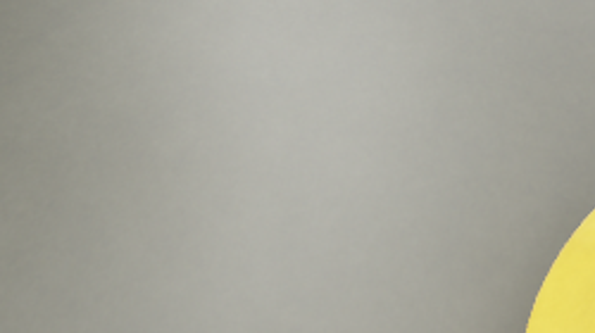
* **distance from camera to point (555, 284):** 0.139 metres.
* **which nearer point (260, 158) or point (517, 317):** Point (517, 317).
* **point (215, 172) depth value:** 0.220 metres.
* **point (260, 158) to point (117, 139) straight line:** 0.045 metres.
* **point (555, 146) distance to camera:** 0.212 metres.
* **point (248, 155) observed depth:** 0.223 metres.
